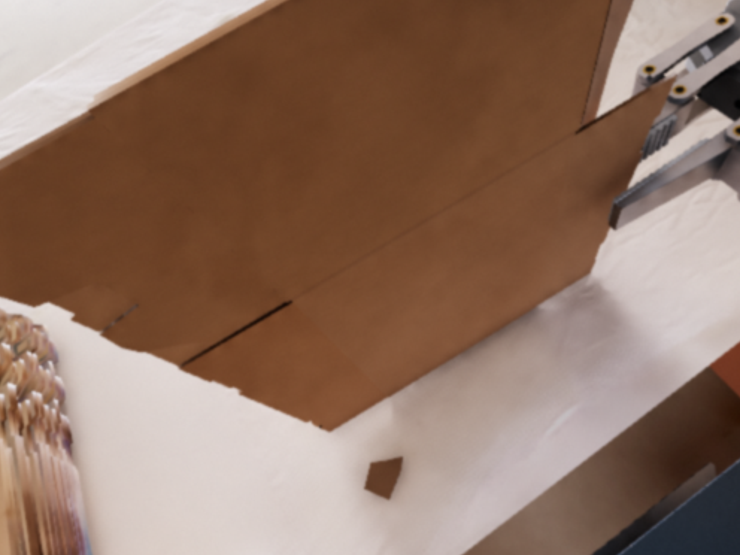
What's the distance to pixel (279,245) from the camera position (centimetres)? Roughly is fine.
15
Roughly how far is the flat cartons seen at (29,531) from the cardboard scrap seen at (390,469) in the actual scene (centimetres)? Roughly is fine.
24
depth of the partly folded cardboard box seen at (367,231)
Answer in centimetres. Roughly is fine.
16
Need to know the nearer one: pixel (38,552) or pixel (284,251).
pixel (284,251)
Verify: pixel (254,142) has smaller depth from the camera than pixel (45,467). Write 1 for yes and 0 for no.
1
